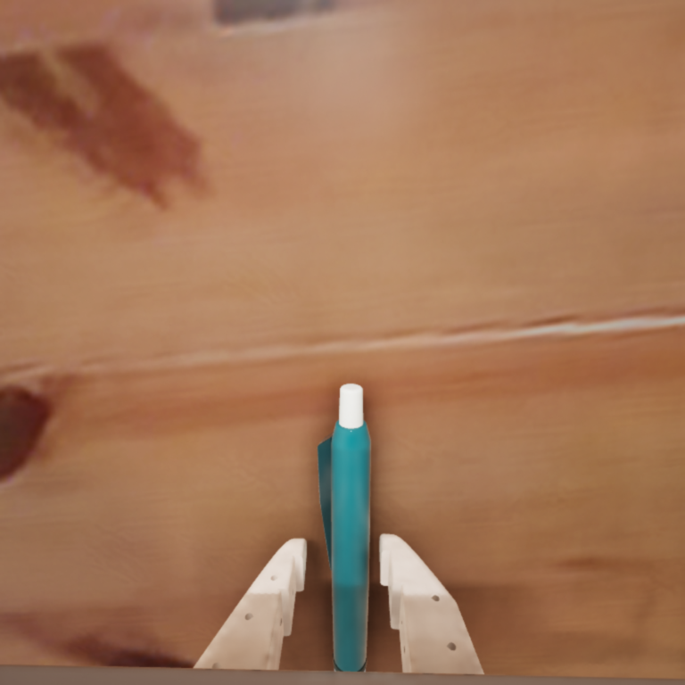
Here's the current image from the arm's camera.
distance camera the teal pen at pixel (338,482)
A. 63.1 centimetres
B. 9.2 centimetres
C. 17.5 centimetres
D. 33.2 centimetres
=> B
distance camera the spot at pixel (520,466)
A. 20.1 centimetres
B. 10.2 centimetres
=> B
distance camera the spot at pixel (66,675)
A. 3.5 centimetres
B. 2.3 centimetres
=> B
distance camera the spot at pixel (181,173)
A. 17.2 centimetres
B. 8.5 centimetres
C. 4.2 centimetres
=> B
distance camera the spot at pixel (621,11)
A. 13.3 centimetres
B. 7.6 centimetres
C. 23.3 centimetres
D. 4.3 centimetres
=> B
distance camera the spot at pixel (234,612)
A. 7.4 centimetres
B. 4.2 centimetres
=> A
